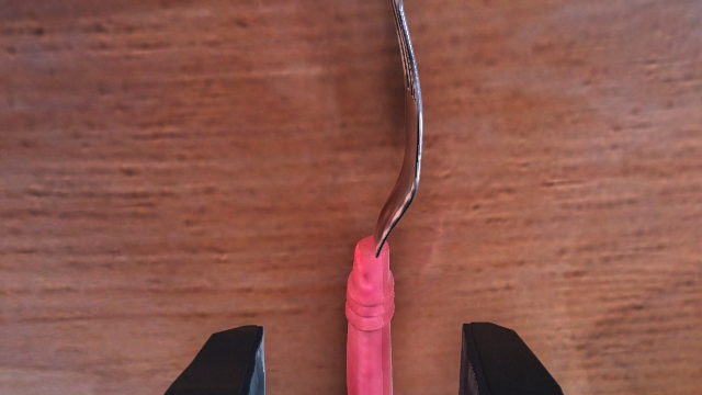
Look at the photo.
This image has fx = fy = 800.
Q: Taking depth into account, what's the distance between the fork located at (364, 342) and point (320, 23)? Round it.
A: roughly 7 cm
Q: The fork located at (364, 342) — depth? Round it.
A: roughly 18 cm
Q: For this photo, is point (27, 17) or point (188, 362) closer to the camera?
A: point (27, 17)
